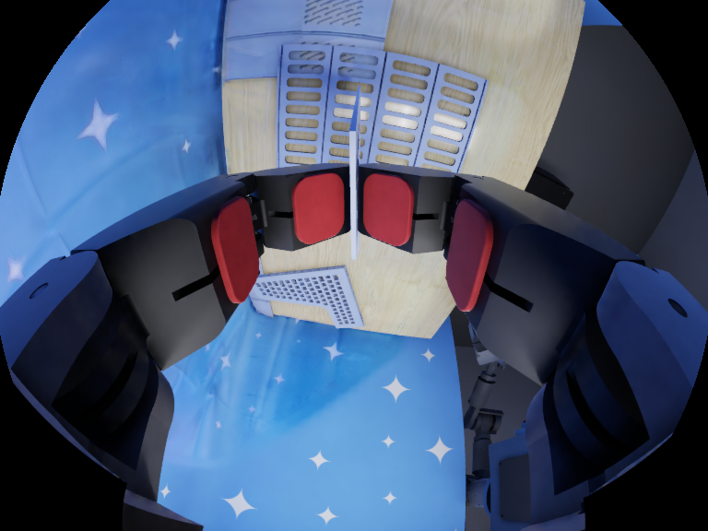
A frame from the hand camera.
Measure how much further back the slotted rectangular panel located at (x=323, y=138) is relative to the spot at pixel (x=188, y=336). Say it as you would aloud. Three hundred twenty-four millimetres
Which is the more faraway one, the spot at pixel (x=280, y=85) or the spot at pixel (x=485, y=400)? The spot at pixel (x=485, y=400)
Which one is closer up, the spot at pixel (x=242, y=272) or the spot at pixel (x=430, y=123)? The spot at pixel (x=242, y=272)
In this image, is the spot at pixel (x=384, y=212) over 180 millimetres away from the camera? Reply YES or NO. NO
